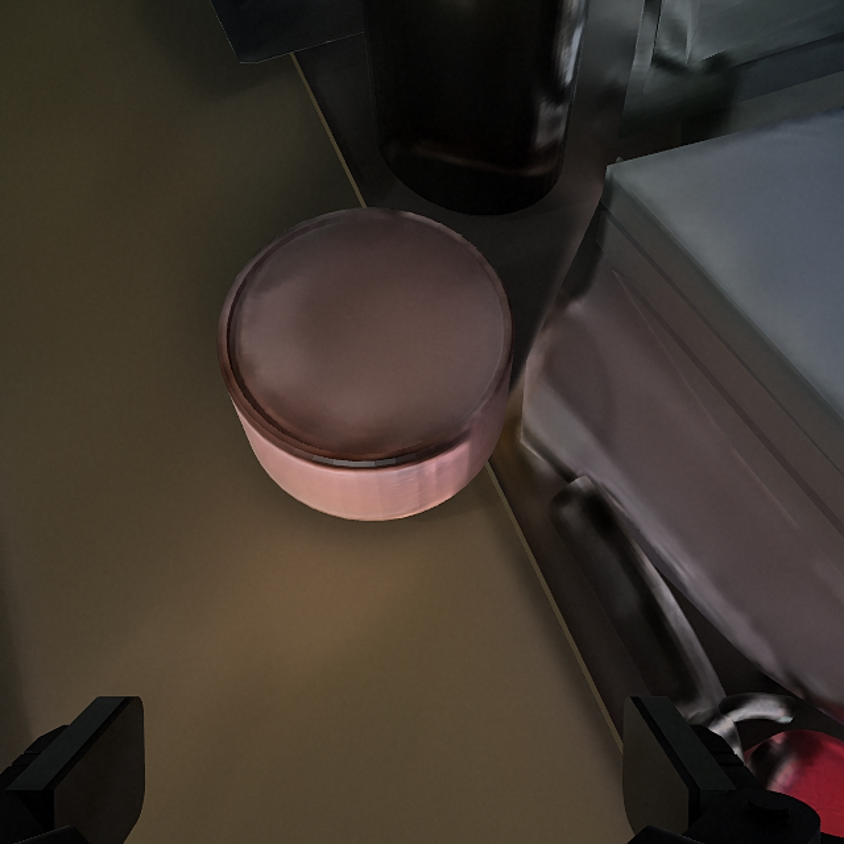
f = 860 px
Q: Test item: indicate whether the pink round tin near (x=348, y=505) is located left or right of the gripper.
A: left
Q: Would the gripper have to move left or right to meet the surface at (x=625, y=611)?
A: right
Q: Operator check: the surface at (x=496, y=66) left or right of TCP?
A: right
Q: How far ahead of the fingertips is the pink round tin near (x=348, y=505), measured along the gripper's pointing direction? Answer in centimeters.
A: approximately 10.0 cm
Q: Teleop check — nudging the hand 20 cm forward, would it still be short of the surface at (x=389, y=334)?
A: no
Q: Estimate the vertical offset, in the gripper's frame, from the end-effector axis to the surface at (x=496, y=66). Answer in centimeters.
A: up 16.1 cm
